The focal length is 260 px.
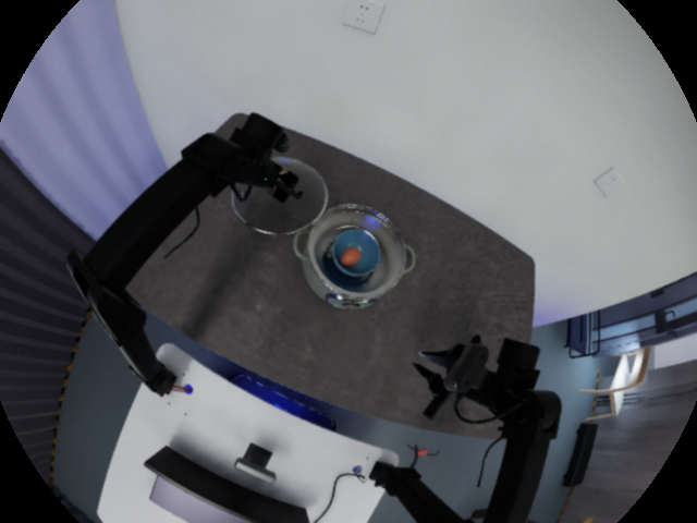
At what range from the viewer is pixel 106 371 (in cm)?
94.1

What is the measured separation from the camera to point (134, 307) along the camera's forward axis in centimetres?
23.4

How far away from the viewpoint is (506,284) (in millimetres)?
846

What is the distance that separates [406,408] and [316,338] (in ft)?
1.032

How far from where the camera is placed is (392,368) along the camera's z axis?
0.644 metres

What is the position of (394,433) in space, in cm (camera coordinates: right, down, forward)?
(26.8, 99.2, 125.2)

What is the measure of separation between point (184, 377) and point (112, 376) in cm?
112.5

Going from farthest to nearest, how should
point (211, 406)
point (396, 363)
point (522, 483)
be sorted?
point (396, 363) > point (211, 406) > point (522, 483)

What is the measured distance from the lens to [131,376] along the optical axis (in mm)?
991

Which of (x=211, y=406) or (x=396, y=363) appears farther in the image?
(x=396, y=363)

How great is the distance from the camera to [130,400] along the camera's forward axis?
0.937m

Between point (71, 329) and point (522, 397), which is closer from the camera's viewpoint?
point (522, 397)

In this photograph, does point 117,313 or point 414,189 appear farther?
point 414,189

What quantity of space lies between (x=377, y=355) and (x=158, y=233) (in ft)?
1.884

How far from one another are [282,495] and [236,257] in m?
0.645

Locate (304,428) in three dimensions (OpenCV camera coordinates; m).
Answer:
(-0.109, 0.411, 0.539)

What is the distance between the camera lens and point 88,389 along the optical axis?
33.49 inches

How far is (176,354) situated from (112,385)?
1130 mm

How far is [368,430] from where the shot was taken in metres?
1.229

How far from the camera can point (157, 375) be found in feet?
1.268

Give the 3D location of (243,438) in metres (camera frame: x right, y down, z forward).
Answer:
(-0.255, 0.429, 0.489)

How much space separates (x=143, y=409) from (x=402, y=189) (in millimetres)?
1045

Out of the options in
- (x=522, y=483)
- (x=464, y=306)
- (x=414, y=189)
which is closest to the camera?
(x=522, y=483)
